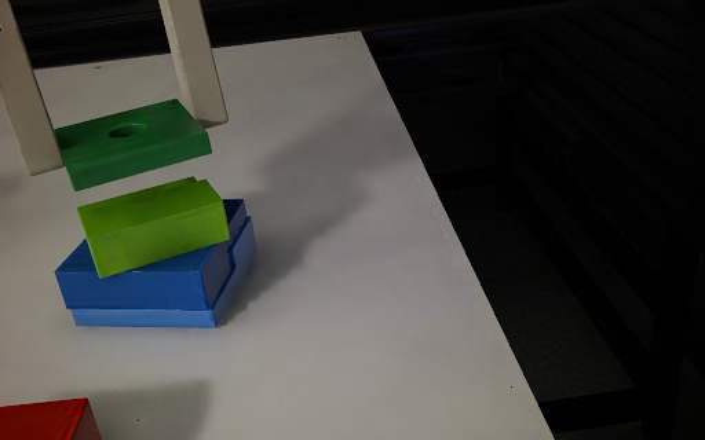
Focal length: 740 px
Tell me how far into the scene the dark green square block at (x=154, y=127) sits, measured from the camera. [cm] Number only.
33.2
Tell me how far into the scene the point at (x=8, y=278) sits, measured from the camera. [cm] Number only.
39.0
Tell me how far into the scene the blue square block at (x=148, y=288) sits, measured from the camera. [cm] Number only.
32.5
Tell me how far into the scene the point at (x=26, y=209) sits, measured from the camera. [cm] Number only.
46.5
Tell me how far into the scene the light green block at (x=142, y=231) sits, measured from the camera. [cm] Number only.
31.8
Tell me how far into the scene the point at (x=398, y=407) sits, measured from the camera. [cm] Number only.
27.5
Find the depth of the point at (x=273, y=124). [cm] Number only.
55.8
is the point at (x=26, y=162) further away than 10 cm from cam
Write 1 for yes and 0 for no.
1
